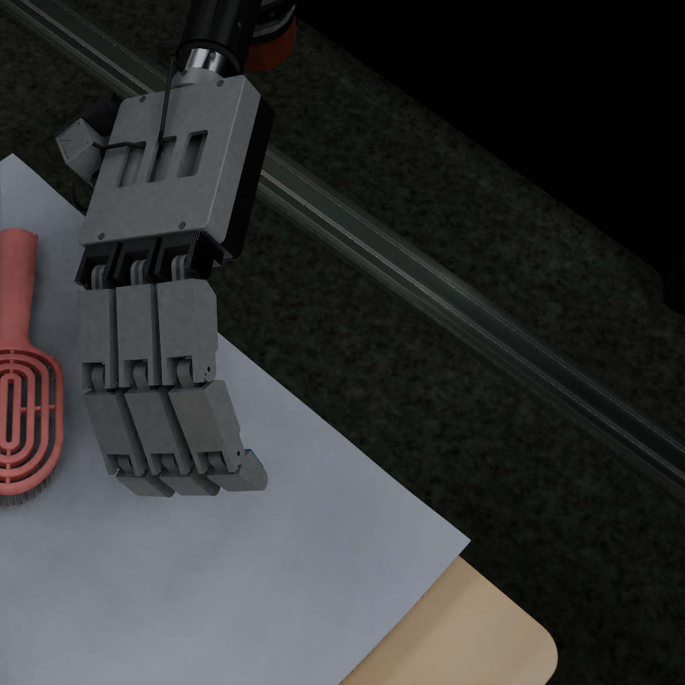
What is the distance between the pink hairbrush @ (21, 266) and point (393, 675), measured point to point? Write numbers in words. four hundred six millimetres
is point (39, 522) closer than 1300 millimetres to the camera yes
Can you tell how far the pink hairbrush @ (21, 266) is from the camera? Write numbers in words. eight hundred ninety-eight millimetres
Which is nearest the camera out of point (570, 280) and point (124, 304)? point (124, 304)
